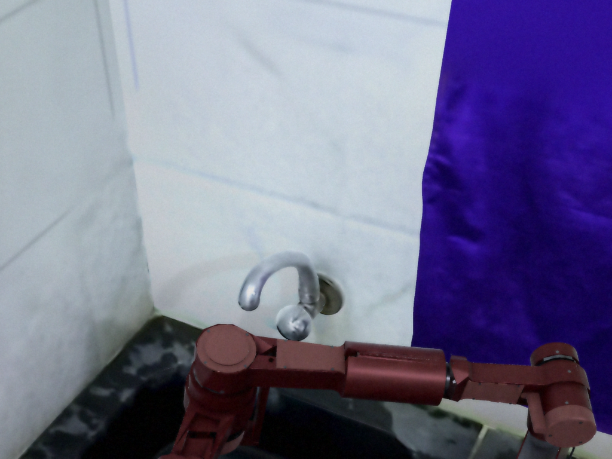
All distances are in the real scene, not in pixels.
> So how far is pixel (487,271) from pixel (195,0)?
approx. 1.7 ft
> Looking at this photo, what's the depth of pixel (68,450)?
approx. 4.7 ft
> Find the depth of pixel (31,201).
approx. 4.3 ft
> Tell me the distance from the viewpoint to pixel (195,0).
approx. 4.2 ft
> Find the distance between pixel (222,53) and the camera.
approx. 4.3 ft
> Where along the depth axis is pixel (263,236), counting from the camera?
approx. 4.8 ft
